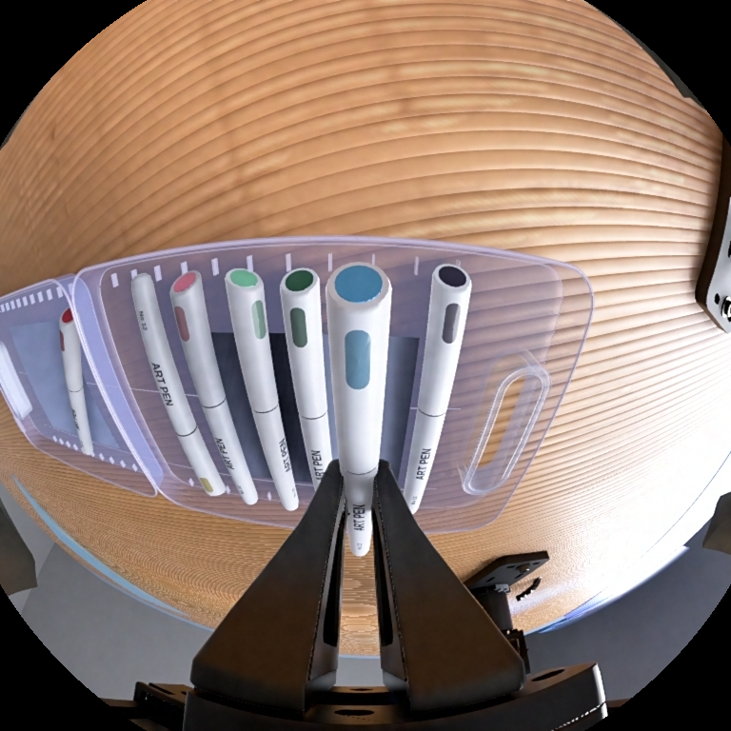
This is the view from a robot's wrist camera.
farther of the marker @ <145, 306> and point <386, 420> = Point <386, 420>.
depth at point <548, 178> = 75 mm.
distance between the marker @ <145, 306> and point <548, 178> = 158 mm.
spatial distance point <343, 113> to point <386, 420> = 121 mm.
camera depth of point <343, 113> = 69 mm.
